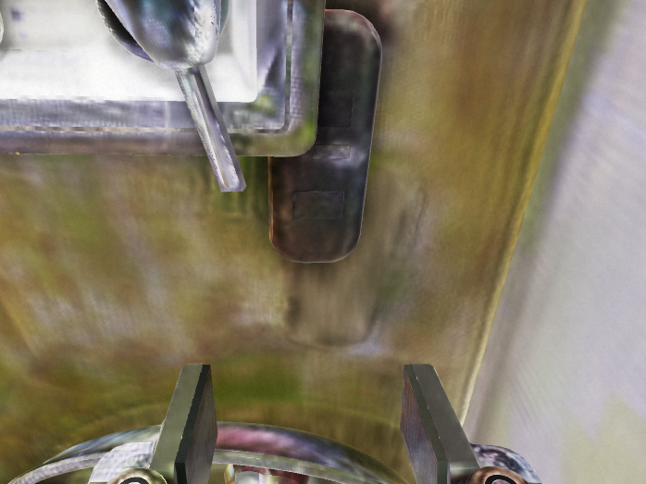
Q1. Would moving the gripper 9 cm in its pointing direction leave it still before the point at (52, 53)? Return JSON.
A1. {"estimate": false}

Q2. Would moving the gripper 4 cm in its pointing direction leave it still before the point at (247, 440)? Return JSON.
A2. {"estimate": true}

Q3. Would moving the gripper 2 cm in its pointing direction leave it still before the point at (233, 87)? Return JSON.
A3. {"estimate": true}

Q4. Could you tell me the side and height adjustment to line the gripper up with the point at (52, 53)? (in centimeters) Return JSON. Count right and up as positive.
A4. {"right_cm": -7.9, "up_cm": 9.0}

